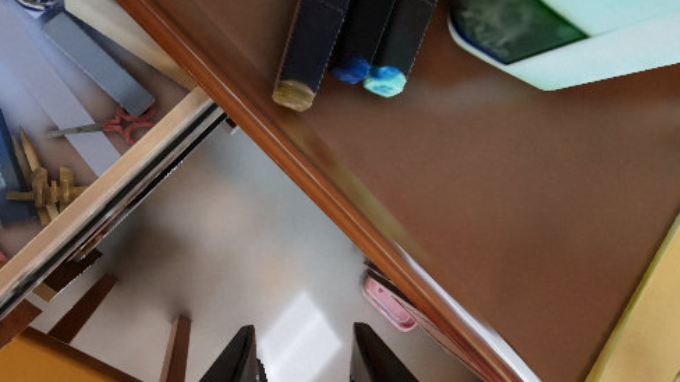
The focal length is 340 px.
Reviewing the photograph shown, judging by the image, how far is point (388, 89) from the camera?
114 mm

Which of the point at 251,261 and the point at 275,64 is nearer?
the point at 275,64

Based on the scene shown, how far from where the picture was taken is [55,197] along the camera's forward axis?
0.904 feet

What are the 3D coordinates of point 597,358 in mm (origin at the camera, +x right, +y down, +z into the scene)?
(120, 79, 178)

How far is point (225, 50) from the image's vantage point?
10.4 centimetres

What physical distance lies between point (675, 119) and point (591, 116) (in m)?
0.057

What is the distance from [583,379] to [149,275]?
32.96 inches

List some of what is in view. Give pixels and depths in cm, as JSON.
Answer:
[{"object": "ruler", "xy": [42, 80], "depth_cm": 27.6}]

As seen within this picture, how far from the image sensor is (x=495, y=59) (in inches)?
5.35

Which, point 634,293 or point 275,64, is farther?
point 634,293

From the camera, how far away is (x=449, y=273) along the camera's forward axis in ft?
0.467

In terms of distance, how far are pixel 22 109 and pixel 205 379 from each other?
355 millimetres

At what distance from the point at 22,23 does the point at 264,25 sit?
0.322m

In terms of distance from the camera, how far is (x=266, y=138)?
145 millimetres

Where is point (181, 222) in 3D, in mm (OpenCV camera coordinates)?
(-392, 76, 792)

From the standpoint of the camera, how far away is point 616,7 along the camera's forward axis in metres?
0.096

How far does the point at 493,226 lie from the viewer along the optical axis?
149 millimetres

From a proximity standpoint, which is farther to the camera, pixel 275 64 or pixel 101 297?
pixel 101 297
